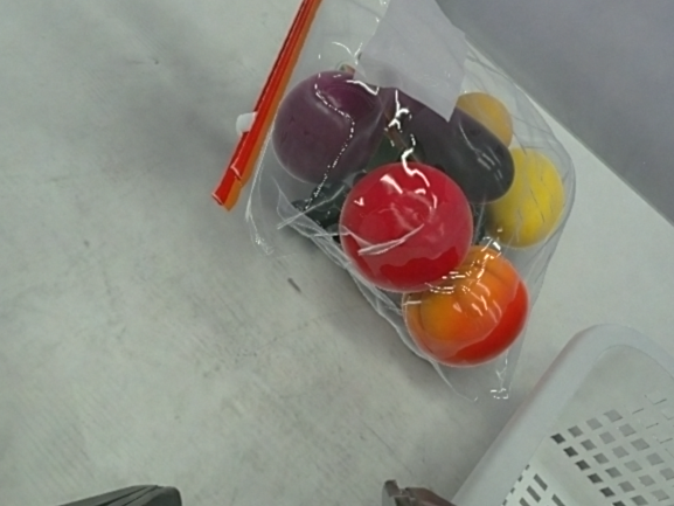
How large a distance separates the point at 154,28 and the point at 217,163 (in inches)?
5.35

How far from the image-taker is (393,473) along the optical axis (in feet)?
0.96

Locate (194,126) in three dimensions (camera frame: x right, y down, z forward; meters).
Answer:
(-0.103, -0.093, 0.362)

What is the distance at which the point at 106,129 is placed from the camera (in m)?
0.34

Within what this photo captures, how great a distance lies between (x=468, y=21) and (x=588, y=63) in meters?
0.14

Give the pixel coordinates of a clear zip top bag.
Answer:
[450,156]

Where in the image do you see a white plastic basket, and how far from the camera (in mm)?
[610,372], 268 mm

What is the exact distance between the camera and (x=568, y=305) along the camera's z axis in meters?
0.40

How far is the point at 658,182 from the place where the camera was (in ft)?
1.68

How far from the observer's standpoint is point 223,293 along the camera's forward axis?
31.0cm

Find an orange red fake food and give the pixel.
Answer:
(507, 324)

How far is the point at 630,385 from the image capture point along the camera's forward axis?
0.27 metres

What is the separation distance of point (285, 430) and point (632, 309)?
320 millimetres

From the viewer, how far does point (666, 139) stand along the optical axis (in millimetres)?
483

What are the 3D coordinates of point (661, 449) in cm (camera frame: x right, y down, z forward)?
(18.2, 10.9, 27.1)

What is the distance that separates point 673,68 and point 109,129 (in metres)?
0.49

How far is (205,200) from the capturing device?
1.103 ft
